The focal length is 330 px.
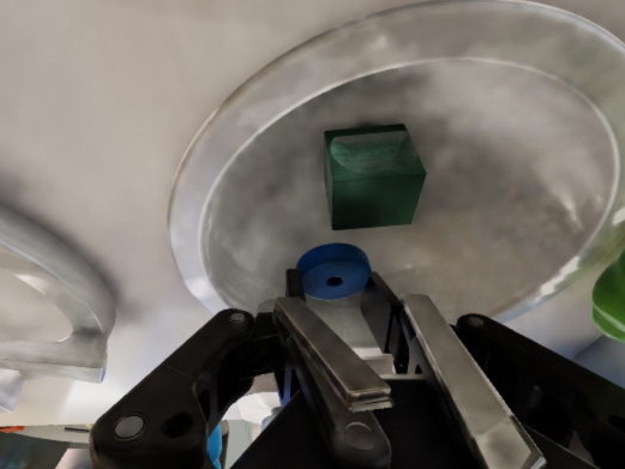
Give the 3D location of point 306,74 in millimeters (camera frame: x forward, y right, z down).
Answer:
(78, -2, -38)

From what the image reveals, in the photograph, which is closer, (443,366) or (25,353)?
(443,366)

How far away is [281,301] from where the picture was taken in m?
0.11

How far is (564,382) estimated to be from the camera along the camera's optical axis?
0.10m

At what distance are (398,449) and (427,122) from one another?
0.13m

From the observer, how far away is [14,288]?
0.424 feet

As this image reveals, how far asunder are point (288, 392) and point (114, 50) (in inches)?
3.91

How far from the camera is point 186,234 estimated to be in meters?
0.11

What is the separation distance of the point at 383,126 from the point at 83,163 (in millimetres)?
120

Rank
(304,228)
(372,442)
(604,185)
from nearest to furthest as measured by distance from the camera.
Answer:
1. (372,442)
2. (604,185)
3. (304,228)

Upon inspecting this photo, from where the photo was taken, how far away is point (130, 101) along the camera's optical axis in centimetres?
8.1

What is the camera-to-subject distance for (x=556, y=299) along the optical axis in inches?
6.38

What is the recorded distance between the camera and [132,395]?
0.244ft

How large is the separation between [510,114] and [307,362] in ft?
0.39

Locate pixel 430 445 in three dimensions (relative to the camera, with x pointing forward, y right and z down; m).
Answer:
(0.074, 0.024, 0.045)

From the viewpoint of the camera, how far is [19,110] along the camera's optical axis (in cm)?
7.9
